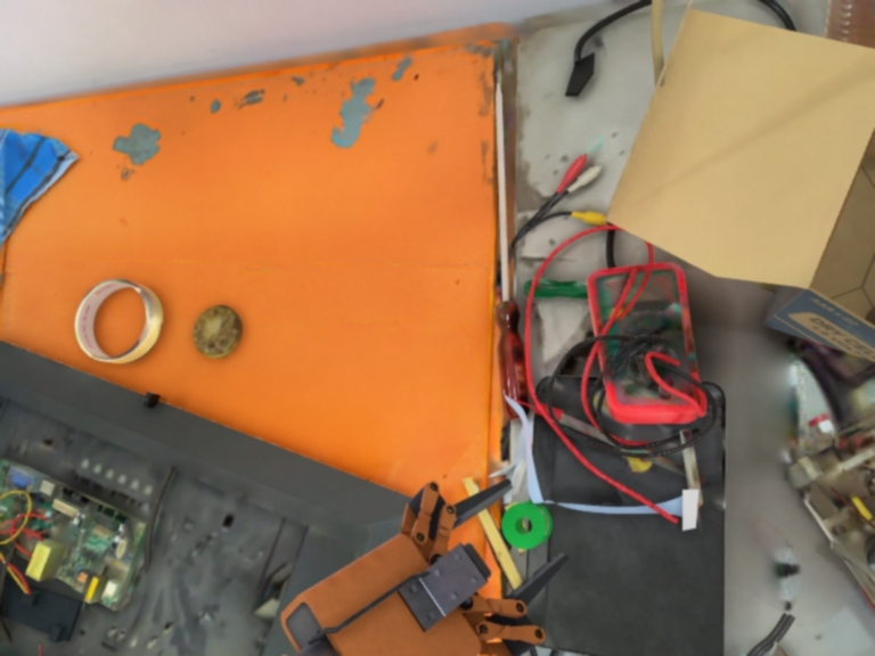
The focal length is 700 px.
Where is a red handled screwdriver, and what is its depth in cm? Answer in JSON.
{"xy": [508, 367], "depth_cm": 60.1}
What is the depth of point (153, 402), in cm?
67.4
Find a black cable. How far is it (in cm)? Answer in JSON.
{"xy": [578, 76], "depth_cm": 65.2}
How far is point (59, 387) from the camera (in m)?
0.694
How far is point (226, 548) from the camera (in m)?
0.618
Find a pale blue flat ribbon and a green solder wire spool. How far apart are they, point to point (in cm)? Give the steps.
Pale blue flat ribbon: at (689, 514), depth ≈ 50.6 cm
Green solder wire spool: at (514, 525), depth ≈ 52.8 cm
Gap across the image ≈ 12.6 cm
Depth gap = 52.8 - 50.6 = 2.2 cm
Distance = √(gap across the image² + depth gap²) = √(12.6² + 2.2²) = 12.8 cm
